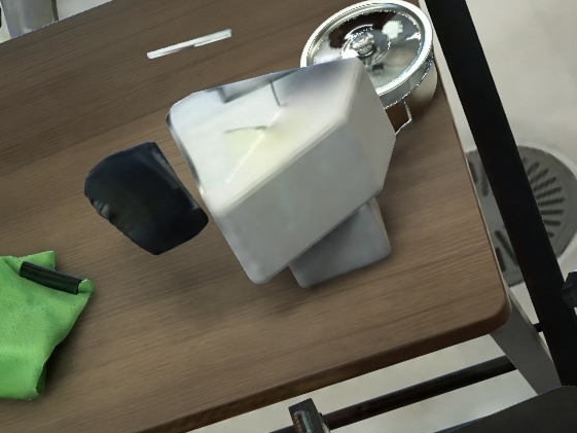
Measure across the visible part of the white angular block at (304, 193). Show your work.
Physical size: about 14.4 cm
Edges: (261, 76), (336, 277)
Size in the image = sqrt((336 - 261)^2 + (277 - 76)^2) = 215 px
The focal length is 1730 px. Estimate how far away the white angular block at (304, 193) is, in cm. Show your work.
Depth = focal length * physical size / size in the image = 1730 * 14.4 / 215 = 115.9 cm
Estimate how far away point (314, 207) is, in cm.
108.2
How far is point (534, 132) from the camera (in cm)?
213.5
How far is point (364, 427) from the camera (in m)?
1.94
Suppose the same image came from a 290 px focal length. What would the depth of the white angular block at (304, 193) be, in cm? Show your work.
Depth = focal length * physical size / size in the image = 290 * 14.4 / 215 = 19.4 cm
